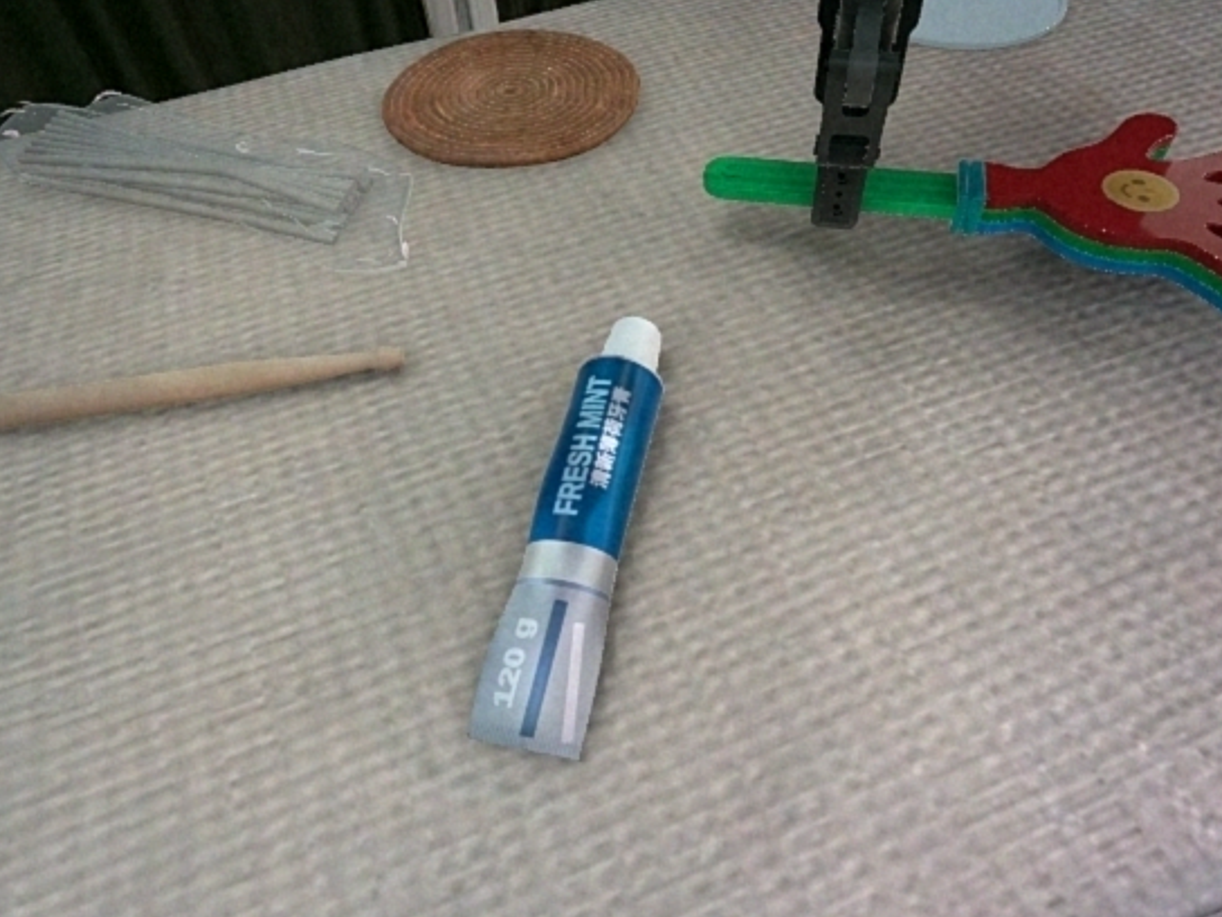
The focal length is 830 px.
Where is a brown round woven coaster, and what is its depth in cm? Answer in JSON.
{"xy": [459, 104], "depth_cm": 52.5}
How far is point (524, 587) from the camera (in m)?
0.303
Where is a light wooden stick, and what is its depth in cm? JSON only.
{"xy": [320, 369], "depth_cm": 38.2}
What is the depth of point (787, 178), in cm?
40.4
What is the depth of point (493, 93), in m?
0.530
